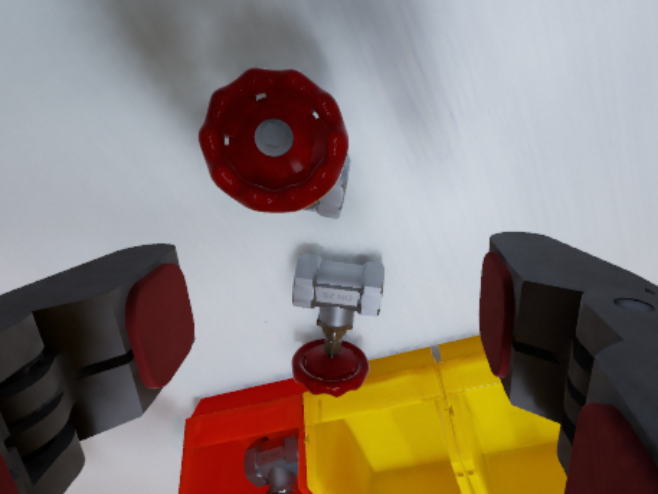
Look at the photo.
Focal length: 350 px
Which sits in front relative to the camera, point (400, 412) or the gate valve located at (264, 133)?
gate valve located at (264, 133)
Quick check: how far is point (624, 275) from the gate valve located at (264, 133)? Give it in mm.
132
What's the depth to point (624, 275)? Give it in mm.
70
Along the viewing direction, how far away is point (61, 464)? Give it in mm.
78
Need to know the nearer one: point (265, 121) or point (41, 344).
point (41, 344)
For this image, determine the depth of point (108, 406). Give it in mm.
91
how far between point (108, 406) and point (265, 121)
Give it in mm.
114
